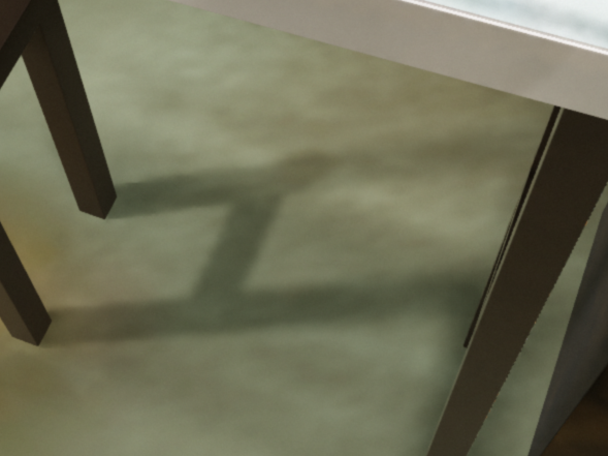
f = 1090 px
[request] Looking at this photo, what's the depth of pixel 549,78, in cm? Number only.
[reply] 24.0
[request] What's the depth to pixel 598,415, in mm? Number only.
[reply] 931
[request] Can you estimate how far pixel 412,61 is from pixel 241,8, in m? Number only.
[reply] 0.041
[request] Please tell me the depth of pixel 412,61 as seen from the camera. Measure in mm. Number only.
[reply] 251
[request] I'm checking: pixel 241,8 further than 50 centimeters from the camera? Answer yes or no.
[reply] no
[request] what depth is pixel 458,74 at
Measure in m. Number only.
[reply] 0.249
